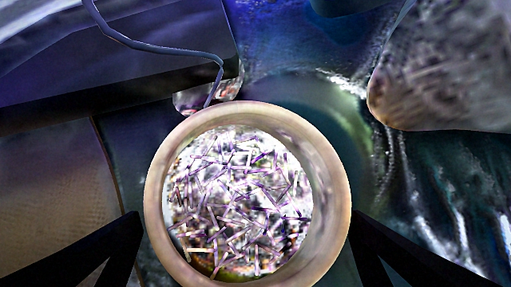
the point at (79, 98) left-right relation to gripper:
left
required lateral move for the point at (485, 50):
right
forward reach from the jaw tips to the point at (485, 50):
0.9 inches
the point at (79, 98) above/below tool axis (wrist cam):
2.0 inches up
claw alignment to the point at (282, 112):
0.7 inches right, 1.7 inches up
the point at (485, 50) above/below tool axis (wrist cam):
2.9 inches up
end effector to the point at (282, 112) axial:
1.2 inches
